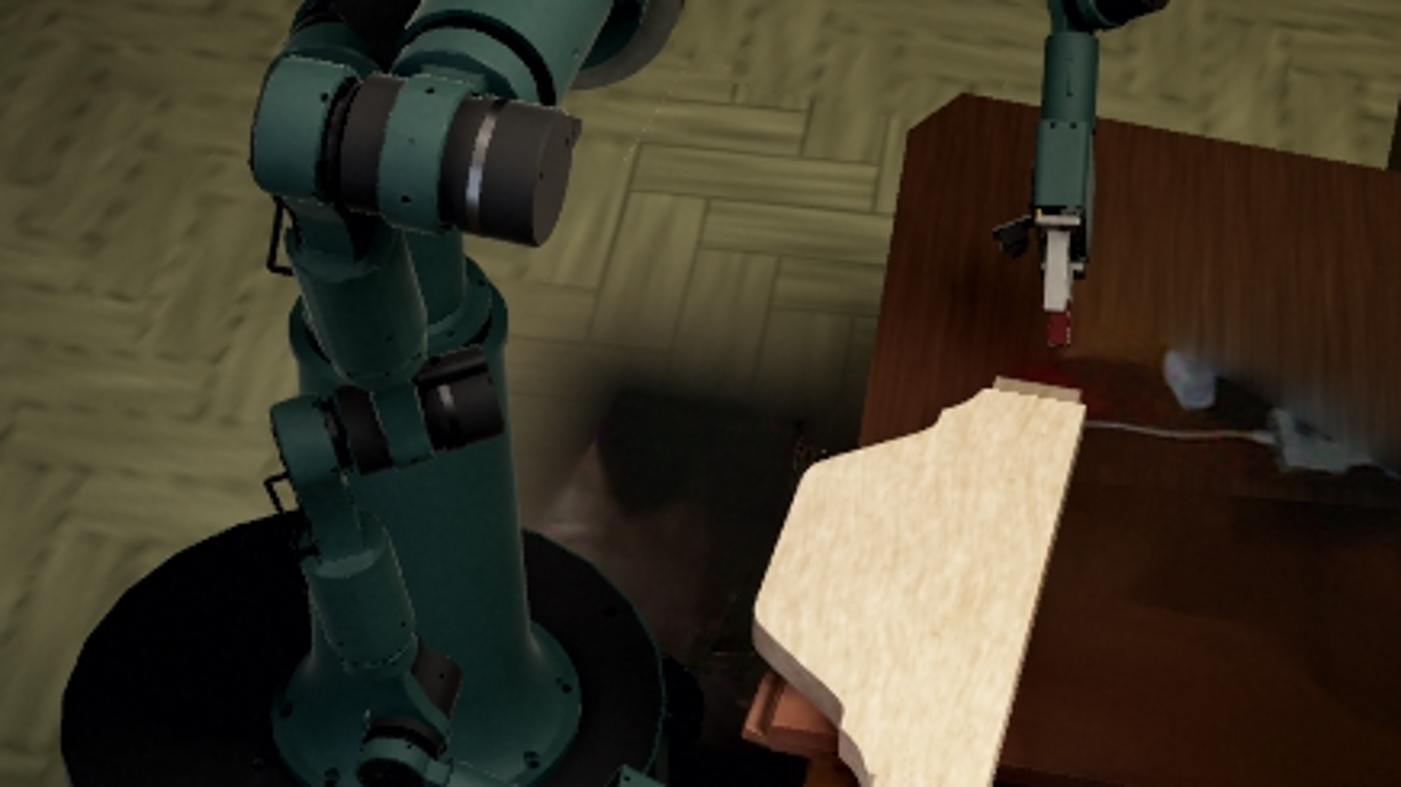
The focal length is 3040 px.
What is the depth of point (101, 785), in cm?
241.1
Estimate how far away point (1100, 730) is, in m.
2.29
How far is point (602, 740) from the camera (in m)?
2.47
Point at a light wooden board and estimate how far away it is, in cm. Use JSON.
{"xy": [939, 586], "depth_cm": 236.6}
